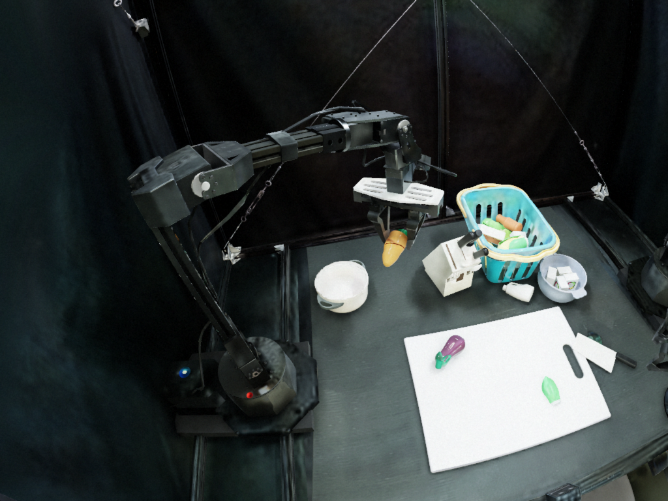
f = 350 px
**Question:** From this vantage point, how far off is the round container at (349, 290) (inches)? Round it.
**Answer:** That's 31 inches.

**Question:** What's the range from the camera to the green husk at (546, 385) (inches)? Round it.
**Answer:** Depth: 21 inches.

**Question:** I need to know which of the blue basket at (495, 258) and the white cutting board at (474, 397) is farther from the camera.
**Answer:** The blue basket is further.

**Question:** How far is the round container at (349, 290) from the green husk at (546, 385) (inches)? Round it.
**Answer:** About 19 inches apart.

